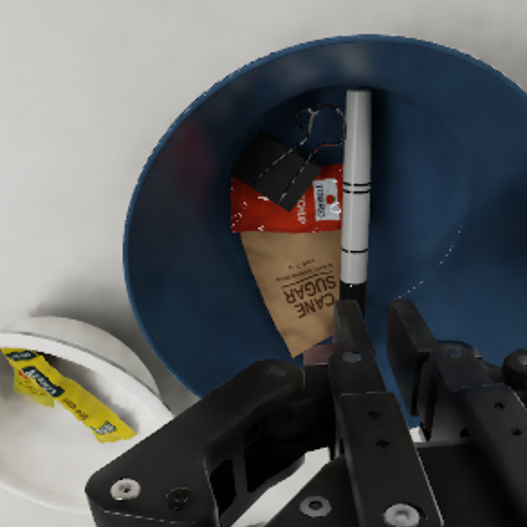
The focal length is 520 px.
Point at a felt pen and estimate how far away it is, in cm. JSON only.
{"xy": [361, 147], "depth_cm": 20.6}
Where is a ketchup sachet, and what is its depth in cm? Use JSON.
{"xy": [325, 186], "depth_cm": 22.8}
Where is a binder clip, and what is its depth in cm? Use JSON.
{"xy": [282, 166], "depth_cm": 21.8}
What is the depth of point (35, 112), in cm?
20.6
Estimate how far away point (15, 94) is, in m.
0.20
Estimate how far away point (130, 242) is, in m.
0.17
